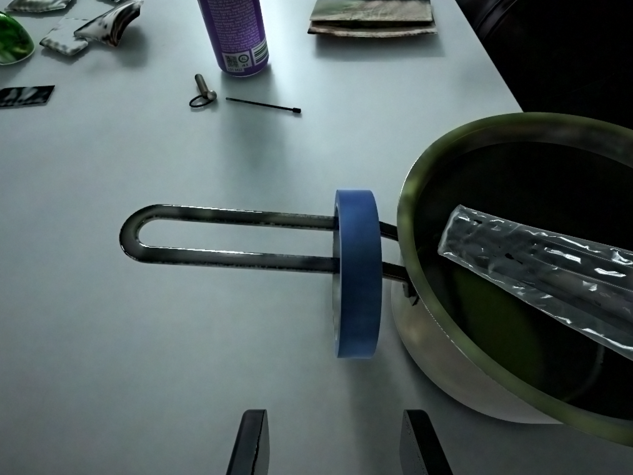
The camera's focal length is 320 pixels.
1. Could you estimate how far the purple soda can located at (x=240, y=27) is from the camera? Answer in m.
It's 0.351 m away.
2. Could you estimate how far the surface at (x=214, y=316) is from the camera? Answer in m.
It's 0.248 m away.
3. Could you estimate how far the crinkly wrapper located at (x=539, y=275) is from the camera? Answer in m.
It's 0.176 m away.
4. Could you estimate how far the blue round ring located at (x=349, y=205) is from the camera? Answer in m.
It's 0.158 m away.
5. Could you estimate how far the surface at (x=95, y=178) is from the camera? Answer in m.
It's 0.329 m away.
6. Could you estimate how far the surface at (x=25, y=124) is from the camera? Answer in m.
It's 0.381 m away.
